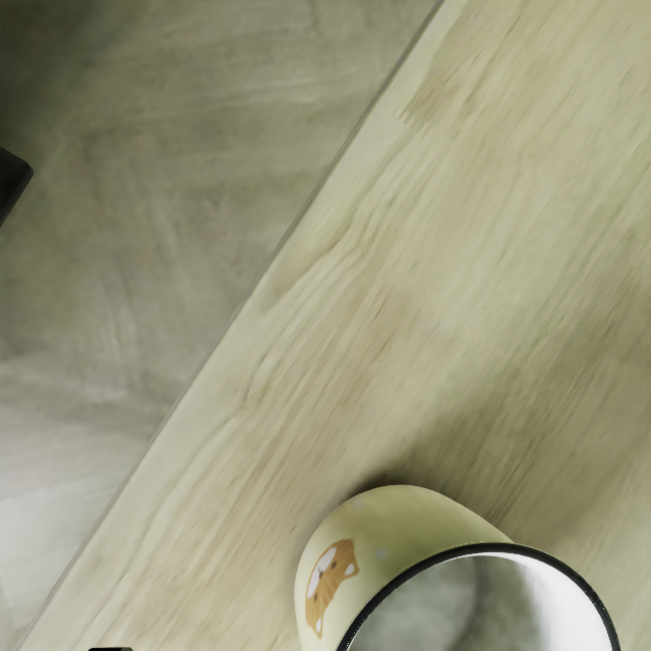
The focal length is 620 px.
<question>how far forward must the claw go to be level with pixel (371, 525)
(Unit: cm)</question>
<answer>8.0 cm.</answer>
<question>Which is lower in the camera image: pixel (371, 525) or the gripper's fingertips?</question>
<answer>The gripper's fingertips.</answer>
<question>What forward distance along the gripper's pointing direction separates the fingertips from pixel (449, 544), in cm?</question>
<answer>6.0 cm.</answer>
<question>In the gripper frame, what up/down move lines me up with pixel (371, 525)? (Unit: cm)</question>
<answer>7.2 cm down.</answer>
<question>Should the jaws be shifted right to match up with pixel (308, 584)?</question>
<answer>No.</answer>
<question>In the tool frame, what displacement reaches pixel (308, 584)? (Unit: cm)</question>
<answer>1.8 cm left, 9.4 cm down and 7.3 cm forward.</answer>
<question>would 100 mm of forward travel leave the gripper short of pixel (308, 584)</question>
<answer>No.</answer>
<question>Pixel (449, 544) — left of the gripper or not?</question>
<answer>No.</answer>
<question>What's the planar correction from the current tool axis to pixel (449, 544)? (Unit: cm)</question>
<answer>2.6 cm right and 5.6 cm down.</answer>
